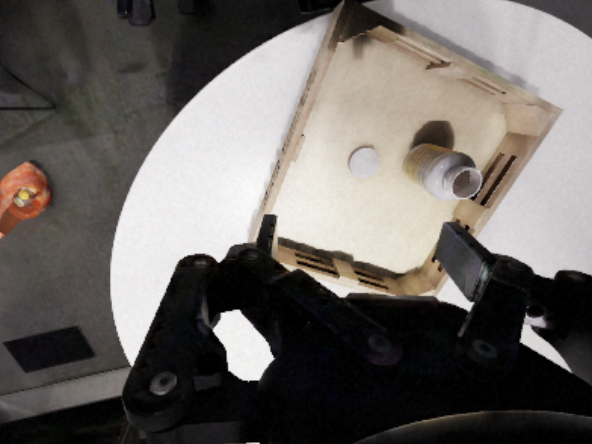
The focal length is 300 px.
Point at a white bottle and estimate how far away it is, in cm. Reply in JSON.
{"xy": [432, 168], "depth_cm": 33.1}
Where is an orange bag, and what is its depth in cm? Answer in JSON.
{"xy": [40, 186], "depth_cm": 131.3}
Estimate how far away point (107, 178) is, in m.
1.397
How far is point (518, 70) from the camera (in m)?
0.367
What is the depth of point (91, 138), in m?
1.324
